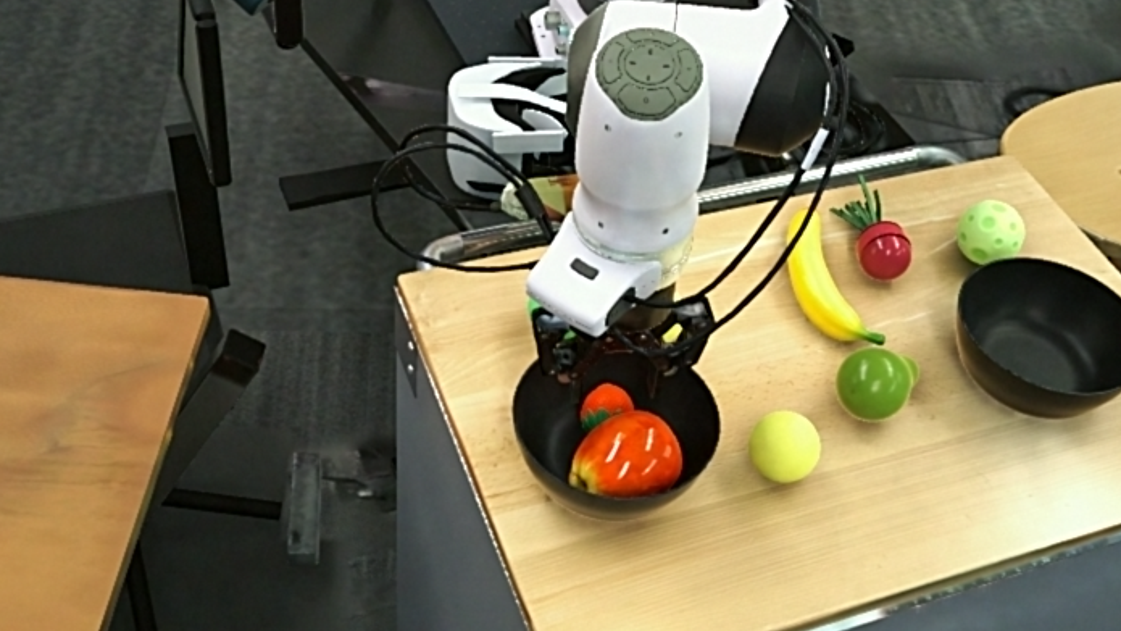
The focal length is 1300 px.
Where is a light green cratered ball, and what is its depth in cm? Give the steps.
Pixel: (997, 221)
Opposite edges: (958, 239), (1022, 223)
Size in pixels = √((1022 − 958)² + (239 − 223)²) = 66 px
Real size ≈ 6.3 cm
Distance = focal length × real size / size in pixels = 1300 × 6.3 / 66 = 124.1 cm
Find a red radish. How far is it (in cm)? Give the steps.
Pixel: (886, 265)
Opposite edges: (860, 258), (911, 258)
Size in pixels = 911 − 860 = 51 px
Real size ≈ 4.8 cm
Distance = focal length × real size / size in pixels = 1300 × 4.8 / 51 = 122.4 cm
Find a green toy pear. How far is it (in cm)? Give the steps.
Pixel: (871, 373)
Opposite edges: (840, 366), (907, 400)
Size in pixels = √((907 − 840)² + (400 − 366)²) = 75 px
Real size ≈ 6.4 cm
Distance = focal length × real size / size in pixels = 1300 × 6.4 / 75 = 110.9 cm
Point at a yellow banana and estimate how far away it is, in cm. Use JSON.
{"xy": [844, 318], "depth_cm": 121.1}
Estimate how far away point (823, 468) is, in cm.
112.3
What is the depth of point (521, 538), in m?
1.046
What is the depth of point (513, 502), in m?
1.069
